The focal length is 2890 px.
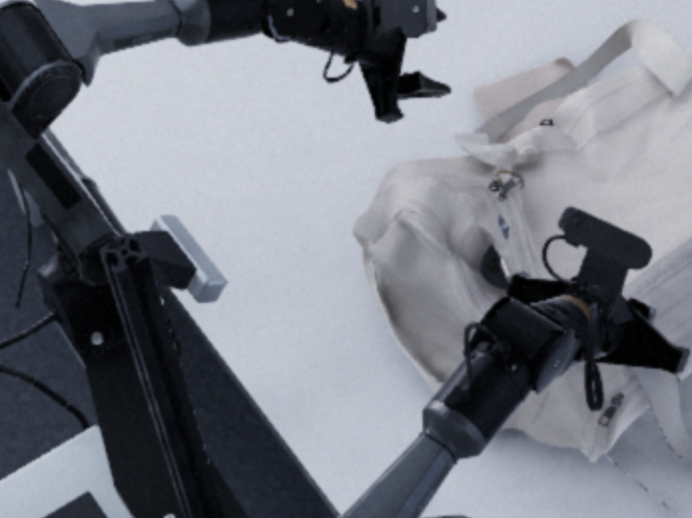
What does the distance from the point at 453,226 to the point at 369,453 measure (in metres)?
0.24

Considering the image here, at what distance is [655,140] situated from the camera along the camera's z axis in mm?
2818

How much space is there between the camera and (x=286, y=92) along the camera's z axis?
9.921ft

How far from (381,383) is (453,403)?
1.908 feet

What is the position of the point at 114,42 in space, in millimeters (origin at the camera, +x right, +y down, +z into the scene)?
(-204, -191, 2550)

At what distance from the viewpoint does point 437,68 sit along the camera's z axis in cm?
302.0

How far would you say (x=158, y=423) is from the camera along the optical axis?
8.294ft

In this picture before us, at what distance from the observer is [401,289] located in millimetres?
2762

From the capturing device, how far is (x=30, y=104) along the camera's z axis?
2506 millimetres

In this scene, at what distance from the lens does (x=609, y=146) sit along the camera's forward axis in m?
2.83

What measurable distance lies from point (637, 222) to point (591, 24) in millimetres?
404

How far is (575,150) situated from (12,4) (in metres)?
0.61

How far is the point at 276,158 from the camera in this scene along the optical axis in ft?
9.77

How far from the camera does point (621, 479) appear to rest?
2.72 metres

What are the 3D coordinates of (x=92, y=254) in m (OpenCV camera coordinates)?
(-0.239, -0.005, 2.725)

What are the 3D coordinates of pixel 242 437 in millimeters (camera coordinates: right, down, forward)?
(-132, 227, 3674)
